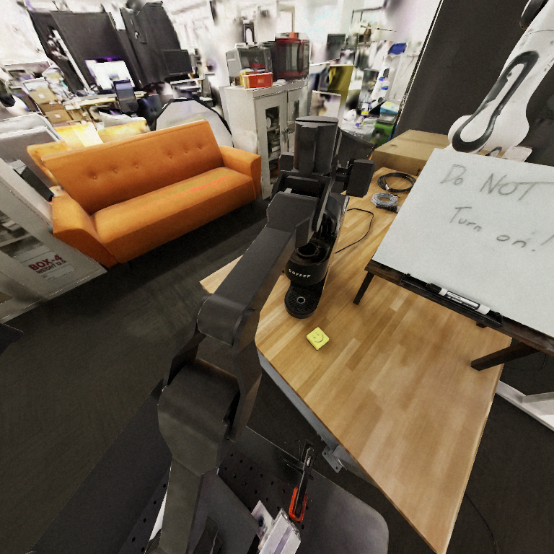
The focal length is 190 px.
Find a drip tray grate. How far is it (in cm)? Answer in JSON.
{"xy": [289, 295], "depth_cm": 68.3}
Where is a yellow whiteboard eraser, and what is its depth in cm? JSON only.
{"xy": [318, 341], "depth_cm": 58.2}
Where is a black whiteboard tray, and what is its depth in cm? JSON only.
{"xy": [411, 283], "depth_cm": 49.1}
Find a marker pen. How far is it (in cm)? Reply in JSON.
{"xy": [455, 298], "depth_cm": 44.4}
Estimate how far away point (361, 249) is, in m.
0.863
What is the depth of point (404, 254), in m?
0.502
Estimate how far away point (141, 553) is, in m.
0.345
